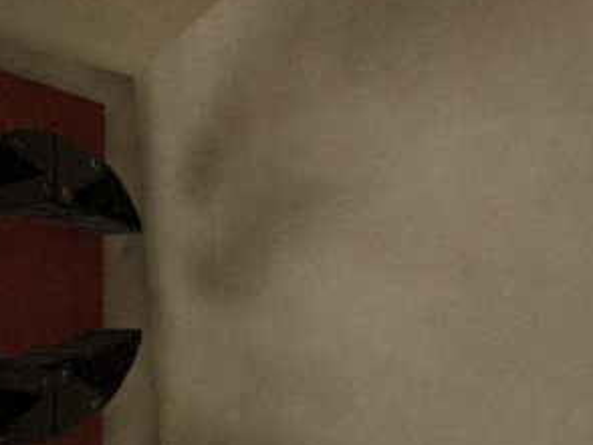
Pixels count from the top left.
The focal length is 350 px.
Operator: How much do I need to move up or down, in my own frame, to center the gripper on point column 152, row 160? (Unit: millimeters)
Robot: Up by 91 mm
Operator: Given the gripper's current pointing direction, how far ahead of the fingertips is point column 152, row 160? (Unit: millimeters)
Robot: 70 mm
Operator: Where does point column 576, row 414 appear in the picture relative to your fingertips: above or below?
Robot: Below
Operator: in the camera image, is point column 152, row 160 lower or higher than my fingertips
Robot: Higher
